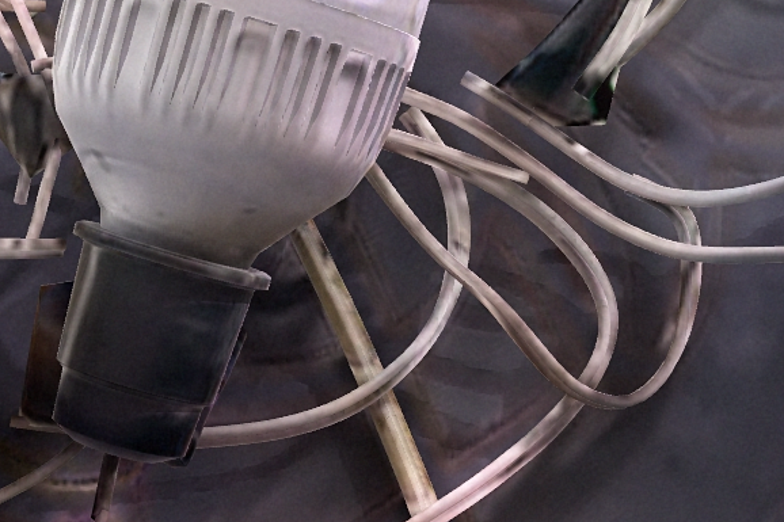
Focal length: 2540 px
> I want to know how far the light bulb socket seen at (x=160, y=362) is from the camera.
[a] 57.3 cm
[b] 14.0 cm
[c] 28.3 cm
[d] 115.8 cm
[a]
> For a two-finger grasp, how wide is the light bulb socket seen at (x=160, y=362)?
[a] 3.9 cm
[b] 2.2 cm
[a]
